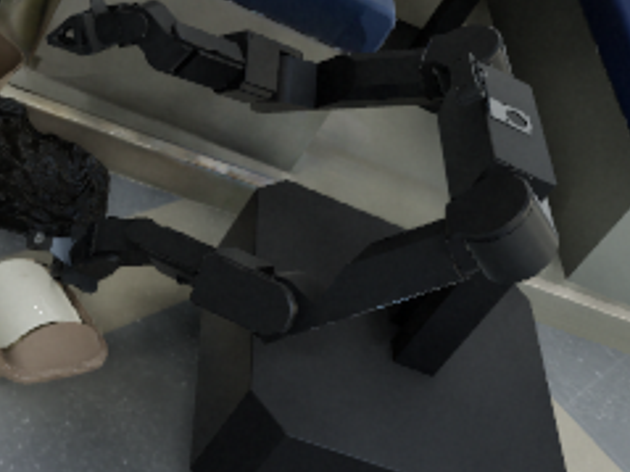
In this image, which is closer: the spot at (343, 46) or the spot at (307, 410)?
The spot at (307, 410).

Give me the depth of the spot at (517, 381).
7.4 feet.

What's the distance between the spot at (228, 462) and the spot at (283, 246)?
1.3 feet.

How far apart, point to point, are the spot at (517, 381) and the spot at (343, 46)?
2.3 feet.

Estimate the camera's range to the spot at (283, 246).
7.2 feet.

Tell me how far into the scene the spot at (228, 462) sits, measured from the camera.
6.5 feet.

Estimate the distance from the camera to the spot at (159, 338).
7.4 feet.

